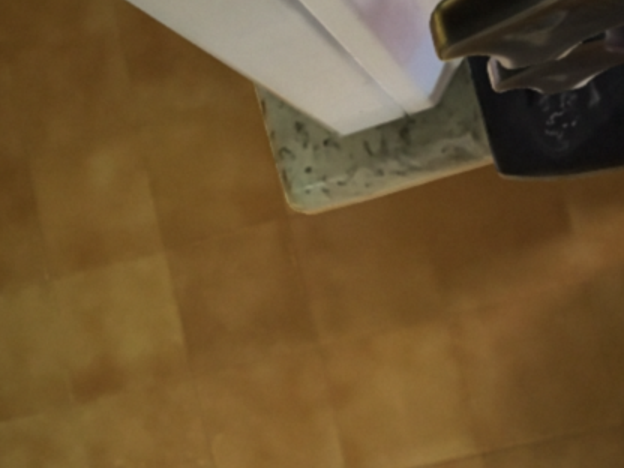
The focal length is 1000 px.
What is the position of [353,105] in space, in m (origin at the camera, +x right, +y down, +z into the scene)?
(0.025, -0.079, 0.615)

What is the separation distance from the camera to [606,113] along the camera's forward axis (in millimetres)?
604

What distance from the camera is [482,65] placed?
0.623 metres

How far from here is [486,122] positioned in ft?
2.037

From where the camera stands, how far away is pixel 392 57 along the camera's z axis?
53.4 centimetres

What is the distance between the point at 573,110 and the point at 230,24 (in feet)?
0.892

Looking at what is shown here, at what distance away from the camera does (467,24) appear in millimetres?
170

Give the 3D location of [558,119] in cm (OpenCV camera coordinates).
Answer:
(15.1, -7.0, 61.0)

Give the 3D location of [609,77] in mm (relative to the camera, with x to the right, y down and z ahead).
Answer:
(181, -95, 605)

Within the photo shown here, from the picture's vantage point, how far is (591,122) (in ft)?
1.988

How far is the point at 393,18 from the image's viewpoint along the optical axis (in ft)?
1.614

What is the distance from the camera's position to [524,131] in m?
0.615

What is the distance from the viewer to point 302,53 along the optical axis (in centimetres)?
48.3

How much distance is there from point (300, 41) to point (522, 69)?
0.204 metres
